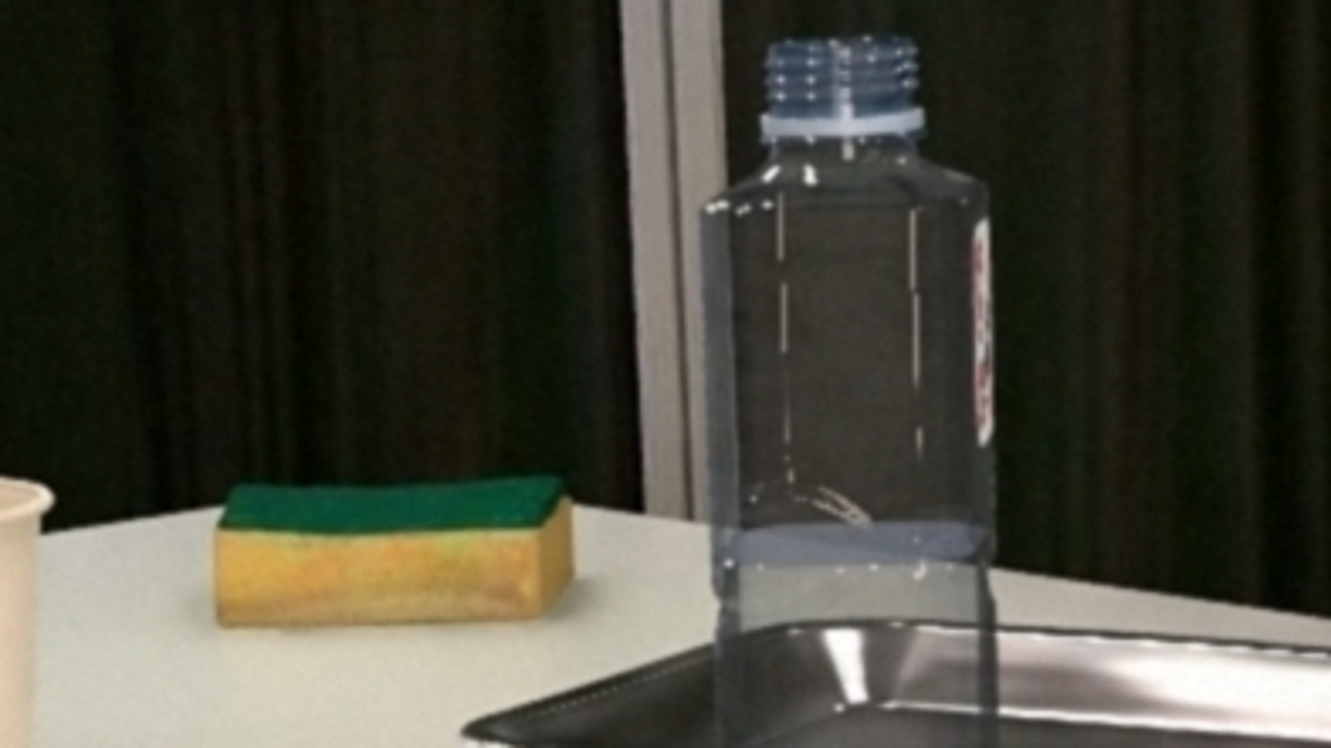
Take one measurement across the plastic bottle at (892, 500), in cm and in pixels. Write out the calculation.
True size: about 5.8 cm
Edges: (708, 506), (995, 498)
Size in pixels = sqrt((995 - 708)^2 + (506 - 498)^2) = 287 px
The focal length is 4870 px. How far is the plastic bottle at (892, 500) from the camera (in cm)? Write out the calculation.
Depth = focal length * true size / size in pixels = 4870 * 5.8 / 287 = 98.4 cm
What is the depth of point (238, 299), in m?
1.95
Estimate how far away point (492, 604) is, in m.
1.36
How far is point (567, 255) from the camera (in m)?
1.68
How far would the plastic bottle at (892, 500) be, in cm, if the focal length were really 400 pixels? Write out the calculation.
Depth = focal length * true size / size in pixels = 400 * 5.8 / 287 = 8.1 cm
